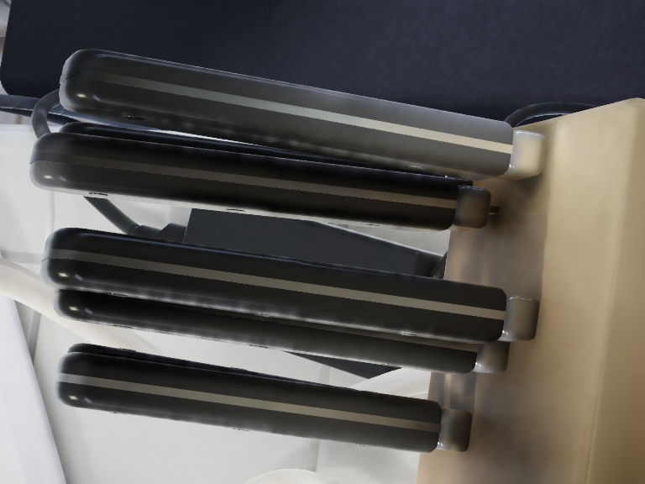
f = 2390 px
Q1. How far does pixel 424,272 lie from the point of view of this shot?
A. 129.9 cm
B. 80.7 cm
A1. B

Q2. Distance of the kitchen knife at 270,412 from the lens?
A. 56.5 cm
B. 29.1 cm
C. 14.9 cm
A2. A

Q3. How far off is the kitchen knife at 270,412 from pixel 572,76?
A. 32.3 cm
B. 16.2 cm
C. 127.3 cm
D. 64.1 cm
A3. D

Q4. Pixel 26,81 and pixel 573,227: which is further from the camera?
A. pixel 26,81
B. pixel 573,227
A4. A

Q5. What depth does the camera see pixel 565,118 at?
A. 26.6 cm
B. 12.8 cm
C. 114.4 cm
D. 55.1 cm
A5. D

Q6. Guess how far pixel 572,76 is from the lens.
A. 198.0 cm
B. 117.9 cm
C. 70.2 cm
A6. B

